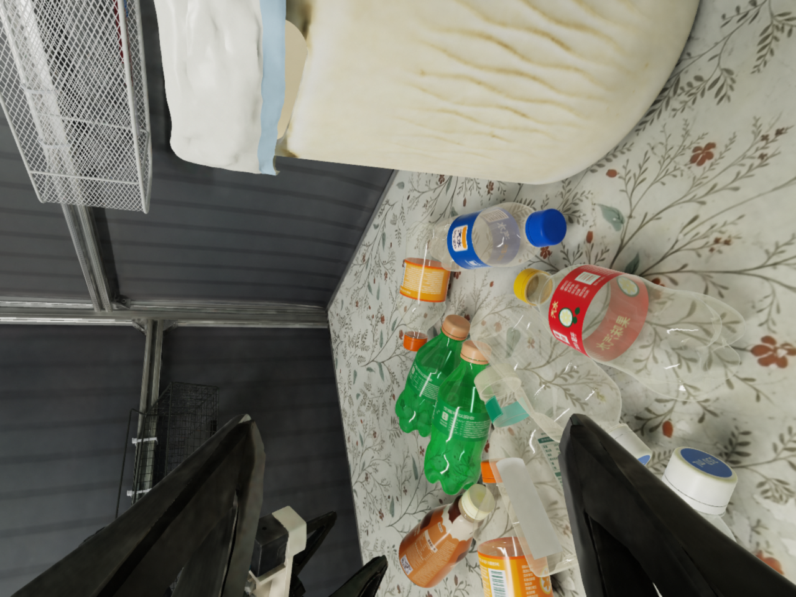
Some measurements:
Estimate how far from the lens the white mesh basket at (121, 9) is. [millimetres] 335
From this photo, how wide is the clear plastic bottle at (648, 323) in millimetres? 59
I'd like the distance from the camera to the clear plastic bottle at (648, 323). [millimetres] 228
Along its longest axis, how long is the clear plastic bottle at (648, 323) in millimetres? 145
